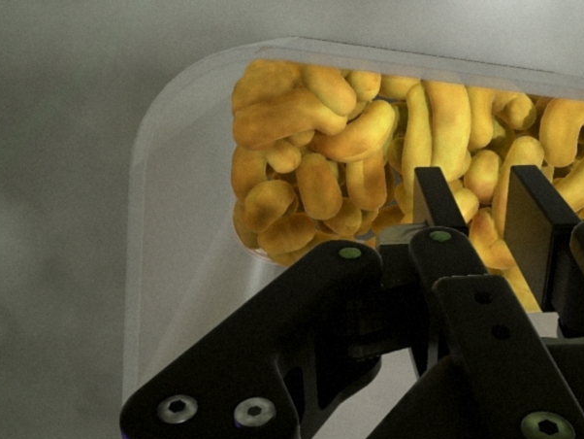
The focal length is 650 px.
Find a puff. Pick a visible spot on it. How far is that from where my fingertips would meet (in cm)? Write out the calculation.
Where the fingertips would meet: at (475, 201), depth ≈ 17.3 cm
Puff: at (263, 204), depth ≈ 23.1 cm
Ahead = object depth - fingertip depth = 23.1 - 17.3 = 5.8 cm
Right of the fingertips ≈ -6.4 cm
Down from the fingertips ≈ -0.2 cm
Straight-line distance = √(ahead² + right² + down²) = √(5.8² + (-6.4)² + (-0.2)²) = 8.6 cm
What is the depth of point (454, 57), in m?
0.263
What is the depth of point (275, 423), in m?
0.082
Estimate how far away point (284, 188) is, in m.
0.237
